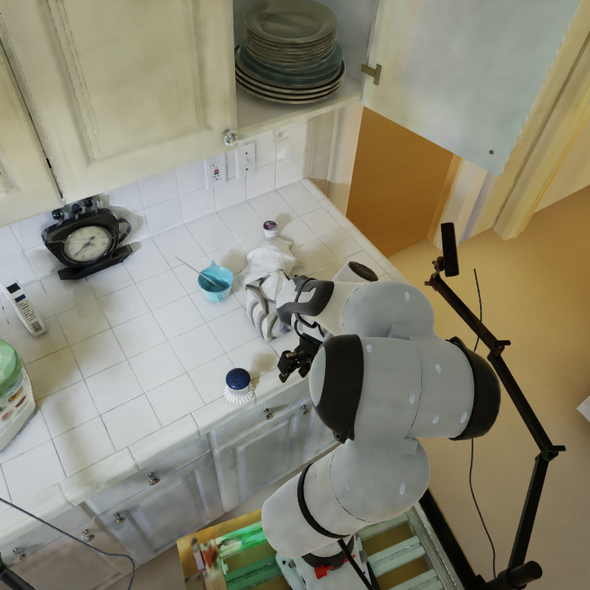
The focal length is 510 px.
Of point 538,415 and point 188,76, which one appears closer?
point 188,76

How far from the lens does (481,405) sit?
1.822 feet

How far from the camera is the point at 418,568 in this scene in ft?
3.654

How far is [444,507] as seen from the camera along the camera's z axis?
2036 millimetres

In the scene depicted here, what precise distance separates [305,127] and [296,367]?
0.836 meters

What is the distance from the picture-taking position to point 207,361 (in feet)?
4.334

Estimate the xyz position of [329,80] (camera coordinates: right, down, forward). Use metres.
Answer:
(0.080, -0.500, 1.194)

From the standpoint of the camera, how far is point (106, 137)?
92.2cm

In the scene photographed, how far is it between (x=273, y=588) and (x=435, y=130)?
3.446 ft

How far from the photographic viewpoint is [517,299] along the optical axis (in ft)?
8.930

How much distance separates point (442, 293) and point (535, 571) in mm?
636

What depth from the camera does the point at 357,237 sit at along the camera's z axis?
5.335ft

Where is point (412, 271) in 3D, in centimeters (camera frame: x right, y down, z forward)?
(64.5, -12.8, 280.1)

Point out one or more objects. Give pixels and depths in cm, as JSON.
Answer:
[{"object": "light blue cup", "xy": [209, 290], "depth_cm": 145.7}, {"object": "black clock", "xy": [84, 243], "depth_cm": 139.7}]

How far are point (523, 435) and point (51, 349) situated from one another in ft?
6.335

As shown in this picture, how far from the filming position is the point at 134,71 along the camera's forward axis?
0.867m

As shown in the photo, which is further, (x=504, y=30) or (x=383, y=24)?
(x=383, y=24)

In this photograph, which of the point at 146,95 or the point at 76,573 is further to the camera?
the point at 76,573
